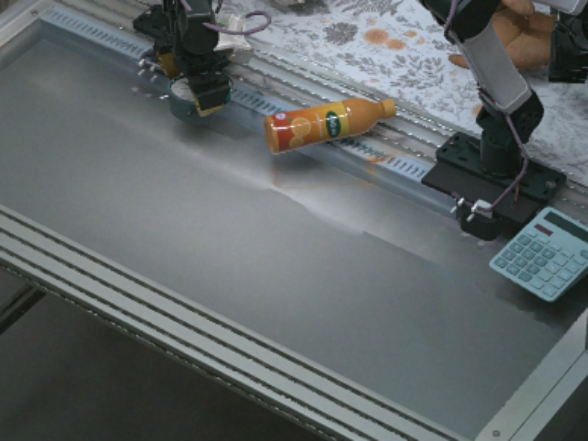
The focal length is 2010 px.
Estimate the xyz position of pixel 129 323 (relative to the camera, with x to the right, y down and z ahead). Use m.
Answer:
(-0.236, 0.148, 2.881)

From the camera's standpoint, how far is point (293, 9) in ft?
11.209

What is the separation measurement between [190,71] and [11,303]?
32.13 inches

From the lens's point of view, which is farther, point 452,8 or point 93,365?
point 93,365

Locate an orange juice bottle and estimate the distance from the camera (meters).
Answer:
(359, 121), 3.125 meters

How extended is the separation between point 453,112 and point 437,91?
6.0cm

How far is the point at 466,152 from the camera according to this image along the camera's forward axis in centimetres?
310.1

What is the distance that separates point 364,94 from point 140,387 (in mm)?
860

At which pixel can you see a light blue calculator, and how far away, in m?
(543, 250), 2.927 m

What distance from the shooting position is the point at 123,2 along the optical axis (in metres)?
3.460

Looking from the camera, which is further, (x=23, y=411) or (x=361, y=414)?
(x=23, y=411)

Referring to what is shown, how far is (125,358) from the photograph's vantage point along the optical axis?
387.9 centimetres

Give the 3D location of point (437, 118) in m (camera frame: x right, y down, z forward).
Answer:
(0.228, -0.162, 3.195)

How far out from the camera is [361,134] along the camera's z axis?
3171 millimetres

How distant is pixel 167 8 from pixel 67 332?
90.5cm

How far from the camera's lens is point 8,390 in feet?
12.564

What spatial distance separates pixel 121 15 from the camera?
3431mm

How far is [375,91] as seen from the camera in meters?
3.251
